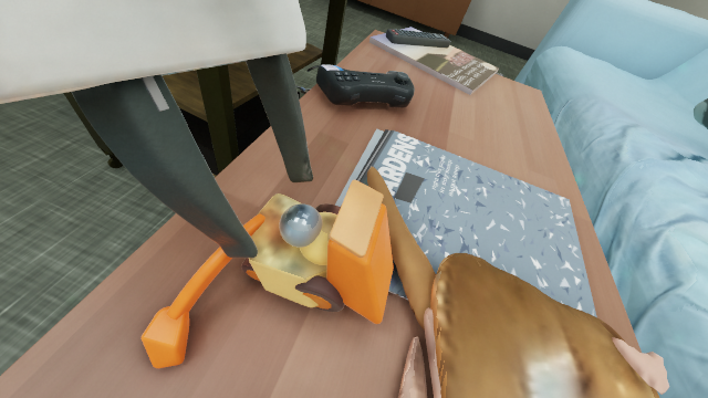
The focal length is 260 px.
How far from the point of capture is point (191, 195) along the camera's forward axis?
11.2 centimetres

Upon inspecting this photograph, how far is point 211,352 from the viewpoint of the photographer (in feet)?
0.571

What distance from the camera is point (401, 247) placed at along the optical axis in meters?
0.233

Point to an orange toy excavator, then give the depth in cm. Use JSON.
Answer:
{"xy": [288, 232], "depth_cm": 16.5}

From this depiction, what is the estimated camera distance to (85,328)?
0.550 ft

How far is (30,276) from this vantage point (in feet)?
1.888

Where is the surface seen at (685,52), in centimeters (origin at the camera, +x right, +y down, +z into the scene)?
(142.1, -62.9, 110.3)

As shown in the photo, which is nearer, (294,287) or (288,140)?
(294,287)

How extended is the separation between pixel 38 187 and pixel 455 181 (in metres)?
1.067

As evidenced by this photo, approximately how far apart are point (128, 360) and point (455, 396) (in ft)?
0.675

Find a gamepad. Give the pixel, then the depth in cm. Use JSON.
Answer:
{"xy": [356, 82], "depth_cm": 37.7}

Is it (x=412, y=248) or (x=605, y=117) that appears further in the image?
(x=605, y=117)

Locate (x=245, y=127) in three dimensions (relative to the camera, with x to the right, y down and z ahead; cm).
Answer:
(-29.1, -19.1, 68.8)

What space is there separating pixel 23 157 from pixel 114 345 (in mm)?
1027

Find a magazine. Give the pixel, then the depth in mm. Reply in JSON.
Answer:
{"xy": [477, 72], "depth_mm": 594}

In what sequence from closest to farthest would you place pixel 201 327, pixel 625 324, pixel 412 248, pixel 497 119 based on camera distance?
pixel 201 327
pixel 412 248
pixel 625 324
pixel 497 119

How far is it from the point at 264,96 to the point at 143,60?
0.110 meters

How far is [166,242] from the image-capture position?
0.700 feet

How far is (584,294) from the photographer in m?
0.265

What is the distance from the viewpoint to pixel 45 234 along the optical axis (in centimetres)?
63.6
